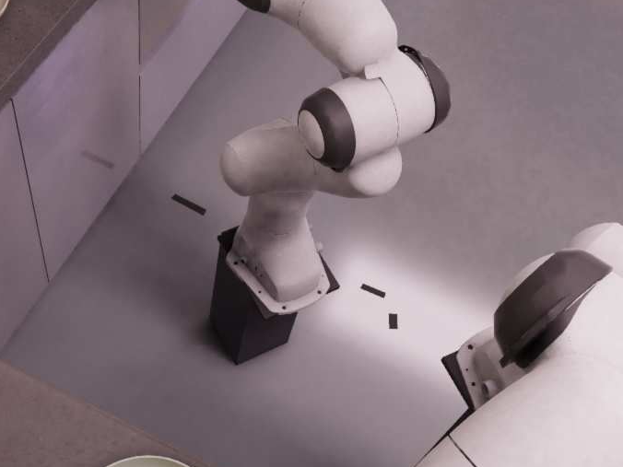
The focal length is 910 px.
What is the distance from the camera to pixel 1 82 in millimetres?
1413

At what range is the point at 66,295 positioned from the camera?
215.6 centimetres

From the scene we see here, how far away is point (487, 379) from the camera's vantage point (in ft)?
4.105

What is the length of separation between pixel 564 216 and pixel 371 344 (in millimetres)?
691

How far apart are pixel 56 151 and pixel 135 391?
2.023ft

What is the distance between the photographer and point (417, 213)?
2438 mm

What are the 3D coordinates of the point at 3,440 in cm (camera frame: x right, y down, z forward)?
(-39.0, 26.3, 113.6)

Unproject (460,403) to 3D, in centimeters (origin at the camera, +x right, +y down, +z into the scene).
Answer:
(35.6, 40.9, 217.8)

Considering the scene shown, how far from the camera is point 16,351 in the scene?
2.066 m

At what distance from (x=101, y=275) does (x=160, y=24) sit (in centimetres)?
62.6

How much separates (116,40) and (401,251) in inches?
37.49

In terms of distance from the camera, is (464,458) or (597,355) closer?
(464,458)

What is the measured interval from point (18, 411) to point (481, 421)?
2.477 ft

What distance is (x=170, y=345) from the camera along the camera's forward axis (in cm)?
213.3

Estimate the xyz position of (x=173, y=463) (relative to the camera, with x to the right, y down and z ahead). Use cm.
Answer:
(-17.3, 29.0, 113.2)

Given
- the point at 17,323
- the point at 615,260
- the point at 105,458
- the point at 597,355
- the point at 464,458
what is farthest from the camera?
the point at 17,323

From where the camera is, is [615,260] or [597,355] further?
[615,260]

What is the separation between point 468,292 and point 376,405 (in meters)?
0.408

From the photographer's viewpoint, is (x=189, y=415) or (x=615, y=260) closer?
(x=615, y=260)

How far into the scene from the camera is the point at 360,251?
2.348m

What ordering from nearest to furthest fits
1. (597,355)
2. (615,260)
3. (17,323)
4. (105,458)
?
1. (597,355)
2. (615,260)
3. (105,458)
4. (17,323)

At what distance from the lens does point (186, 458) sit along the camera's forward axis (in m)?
1.163

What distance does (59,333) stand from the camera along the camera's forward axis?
2.104 m
